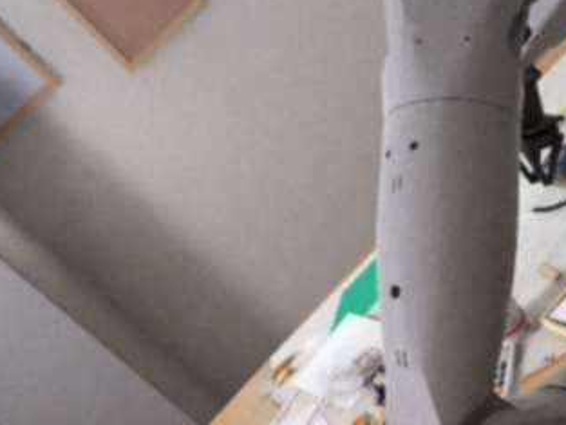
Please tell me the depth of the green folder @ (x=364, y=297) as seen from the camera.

180 cm

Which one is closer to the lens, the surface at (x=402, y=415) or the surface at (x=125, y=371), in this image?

The surface at (x=402, y=415)

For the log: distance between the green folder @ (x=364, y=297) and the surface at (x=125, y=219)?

149 cm

